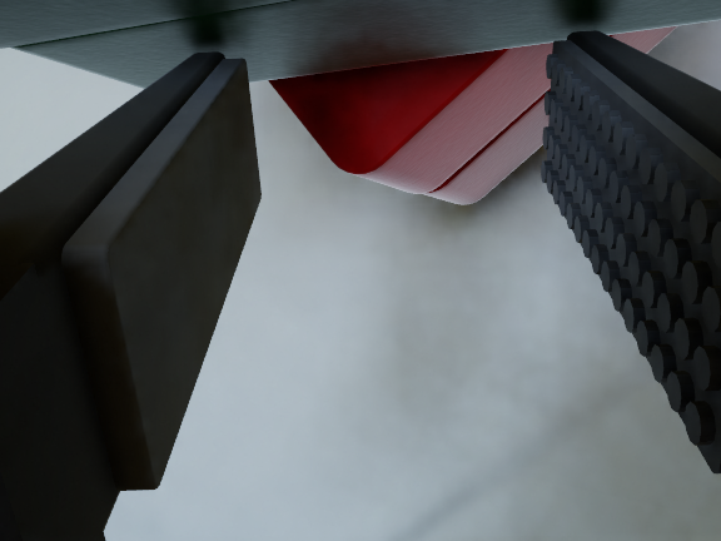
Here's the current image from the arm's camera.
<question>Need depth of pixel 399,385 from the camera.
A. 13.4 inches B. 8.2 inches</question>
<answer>B</answer>
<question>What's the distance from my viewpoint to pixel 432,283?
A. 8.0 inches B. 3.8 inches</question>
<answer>A</answer>
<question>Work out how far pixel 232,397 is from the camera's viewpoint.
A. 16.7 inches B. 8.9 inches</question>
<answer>B</answer>
